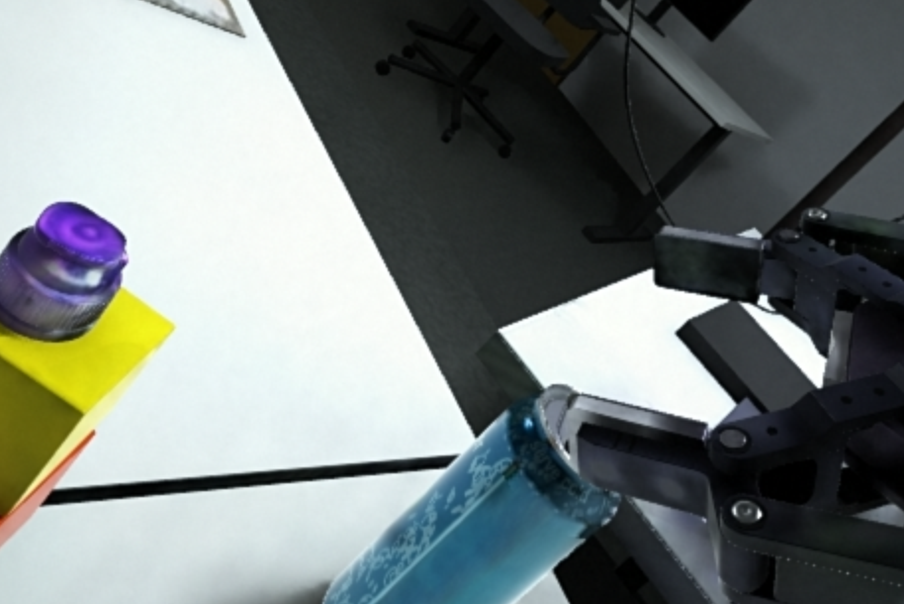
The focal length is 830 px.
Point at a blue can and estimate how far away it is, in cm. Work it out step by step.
Location: (535, 509)
Opposite edges: (421, 493), (523, 595)
Span in pixels = √((523 - 421)² + (595 - 493)²) = 144 px
Real span ≈ 6.3 cm
Distance from the camera = focal length · real span / span in pixels = 830 · 6.3 / 144 = 36.3 cm
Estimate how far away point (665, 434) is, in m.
0.202
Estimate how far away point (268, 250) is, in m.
0.589
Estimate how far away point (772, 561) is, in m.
0.190
